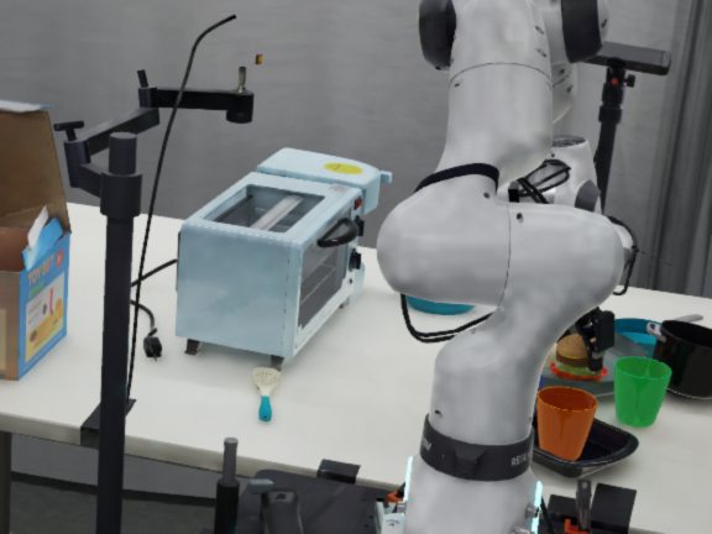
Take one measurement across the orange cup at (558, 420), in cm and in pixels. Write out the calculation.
Actual size ~ 6.9 cm
Endpoints: (537, 415), (590, 428)
Size in the image = sqrt((590 - 537)**2 + (428 - 415)**2) = 55 px
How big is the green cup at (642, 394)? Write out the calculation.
Actual size ~ 10.1 cm
Endpoints: (642, 357), (642, 426)
Size in the image = 426 - 357 = 69 px
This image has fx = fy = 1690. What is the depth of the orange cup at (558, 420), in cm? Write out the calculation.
Distance from the camera = focal length * actual size / size in the image = 1690 * 6.9 / 55 = 212.0 cm
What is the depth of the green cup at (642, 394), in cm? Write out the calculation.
Distance from the camera = focal length * actual size / size in the image = 1690 * 10.1 / 69 = 247.4 cm
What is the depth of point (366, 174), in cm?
270.2
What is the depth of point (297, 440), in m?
2.23
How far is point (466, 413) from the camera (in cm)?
176.9
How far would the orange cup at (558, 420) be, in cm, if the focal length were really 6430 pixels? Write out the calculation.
Distance from the camera = focal length * actual size / size in the image = 6430 * 6.9 / 55 = 806.7 cm
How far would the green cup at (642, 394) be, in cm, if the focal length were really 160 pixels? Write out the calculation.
Distance from the camera = focal length * actual size / size in the image = 160 * 10.1 / 69 = 23.4 cm
